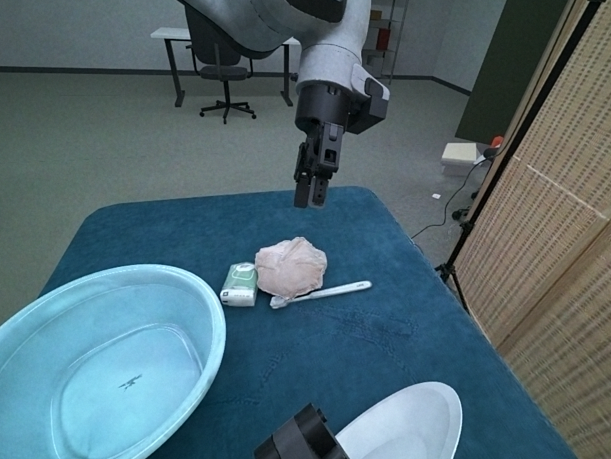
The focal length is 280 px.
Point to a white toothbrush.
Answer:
(276, 302)

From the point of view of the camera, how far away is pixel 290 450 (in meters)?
0.09

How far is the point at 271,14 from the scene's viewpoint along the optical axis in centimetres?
33.7

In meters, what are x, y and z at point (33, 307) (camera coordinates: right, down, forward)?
(-0.331, 0.095, 0.361)

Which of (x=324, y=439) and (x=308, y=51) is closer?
(x=324, y=439)

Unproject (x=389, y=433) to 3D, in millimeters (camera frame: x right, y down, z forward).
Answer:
(80, 194, 265)

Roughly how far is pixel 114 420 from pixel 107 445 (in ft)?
0.08

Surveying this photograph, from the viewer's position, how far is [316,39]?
0.37 metres

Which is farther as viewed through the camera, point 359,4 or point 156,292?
point 156,292

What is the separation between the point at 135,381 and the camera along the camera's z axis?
0.38 m

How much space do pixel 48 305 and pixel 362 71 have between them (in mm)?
505

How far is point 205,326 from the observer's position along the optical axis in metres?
0.40

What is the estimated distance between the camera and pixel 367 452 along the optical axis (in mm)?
268

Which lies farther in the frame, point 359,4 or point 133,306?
point 133,306

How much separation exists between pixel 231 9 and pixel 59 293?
1.402 feet

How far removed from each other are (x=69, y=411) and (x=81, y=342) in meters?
0.09

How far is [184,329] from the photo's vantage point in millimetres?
443

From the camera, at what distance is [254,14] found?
0.35 meters
